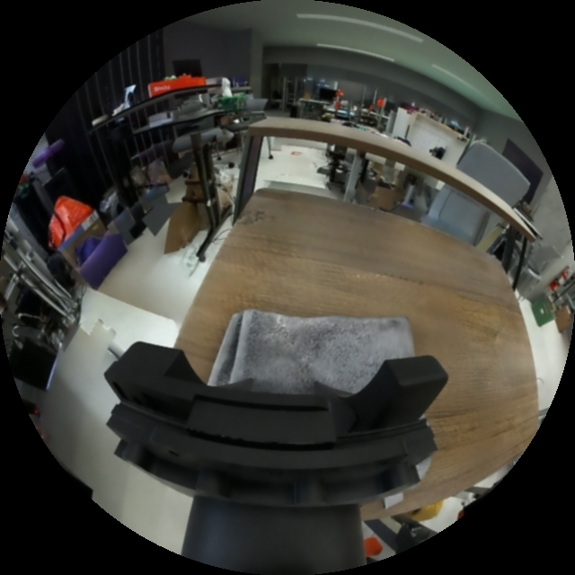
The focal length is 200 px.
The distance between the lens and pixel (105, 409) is 578 mm.
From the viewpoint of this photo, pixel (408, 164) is 203 mm away.
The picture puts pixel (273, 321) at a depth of 165 mm.
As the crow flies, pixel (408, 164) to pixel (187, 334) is 346 mm.
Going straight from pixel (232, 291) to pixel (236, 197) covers 212 mm.
